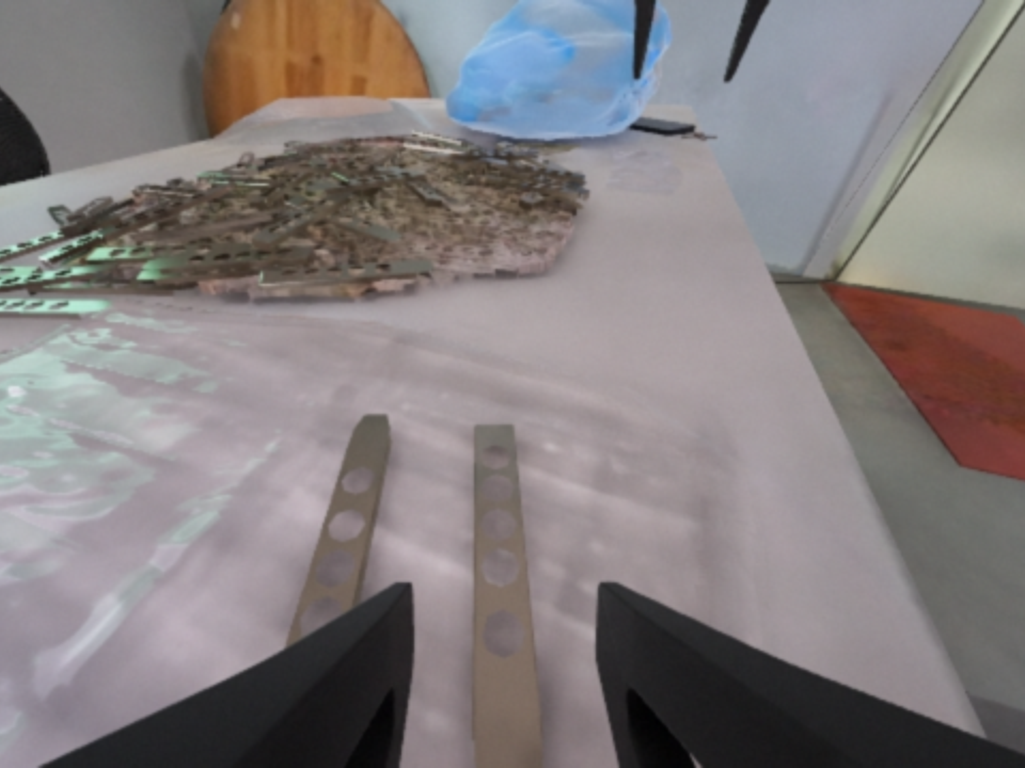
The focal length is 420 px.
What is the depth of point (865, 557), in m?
0.15
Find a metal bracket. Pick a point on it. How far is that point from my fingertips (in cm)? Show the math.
Where the fingertips would meet: pixel (504, 618), depth ≈ 6.9 cm
Metal bracket: pixel (496, 688), depth ≈ 10.7 cm
Ahead = object depth - fingertip depth = 10.7 - 6.9 = 3.8 cm
Right of the fingertips ≈ 0.0 cm
Down from the fingertips ≈ 3.9 cm
Total distance = sqrt(ahead^2 + right^2 + down^2) = sqrt(3.8^2 + 0.0^2 + 3.9^2) = 5.4 cm
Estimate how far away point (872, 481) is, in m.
1.12
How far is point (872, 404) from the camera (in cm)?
135.2
